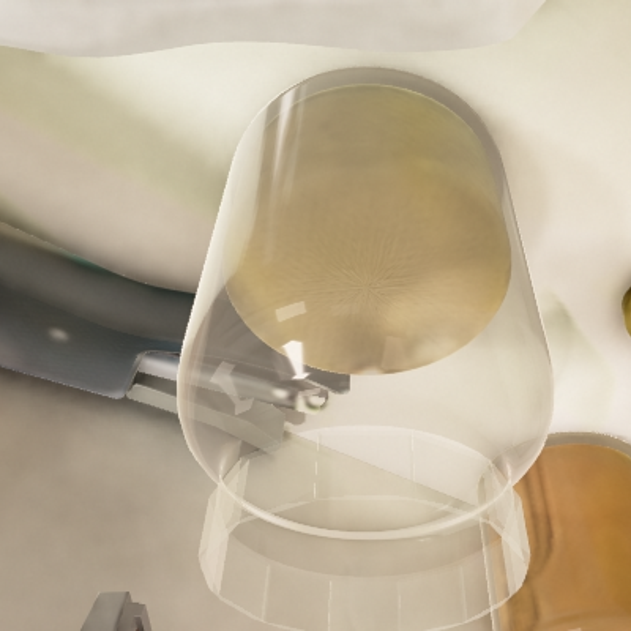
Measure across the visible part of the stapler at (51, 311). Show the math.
Physical size ~ 4.5 cm
Endpoints: (34, 375), (68, 252)
Size in the image = sqrt((68 - 34)**2 + (375 - 252)**2) = 128 px
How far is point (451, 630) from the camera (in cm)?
28.4
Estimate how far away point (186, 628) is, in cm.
21.9
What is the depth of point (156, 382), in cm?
24.8
